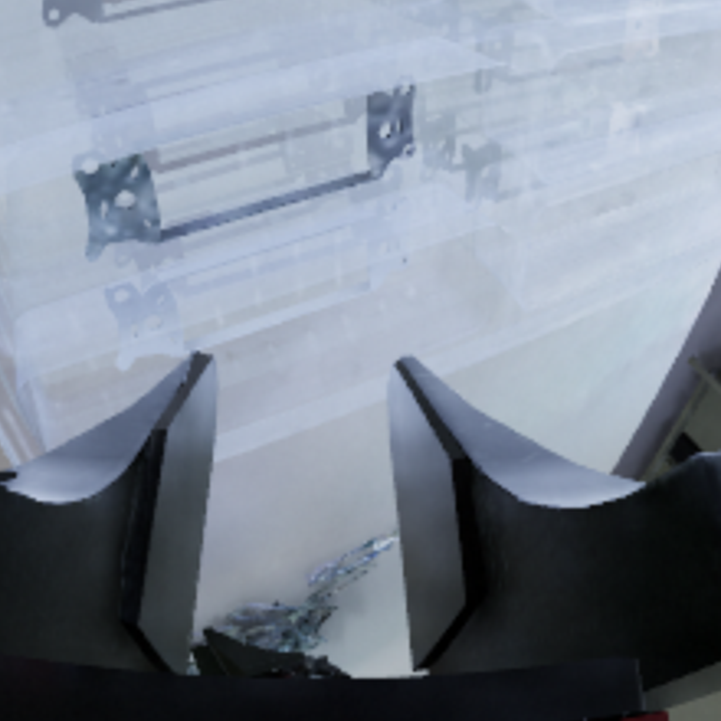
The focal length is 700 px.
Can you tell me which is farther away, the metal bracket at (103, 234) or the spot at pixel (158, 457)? metal bracket at (103, 234)
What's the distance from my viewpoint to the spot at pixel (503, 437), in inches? 3.9
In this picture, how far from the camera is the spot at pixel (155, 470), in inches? 3.6
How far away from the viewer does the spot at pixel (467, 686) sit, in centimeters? 3.1
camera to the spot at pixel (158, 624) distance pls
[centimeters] 9.2
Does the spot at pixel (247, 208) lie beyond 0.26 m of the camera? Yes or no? no
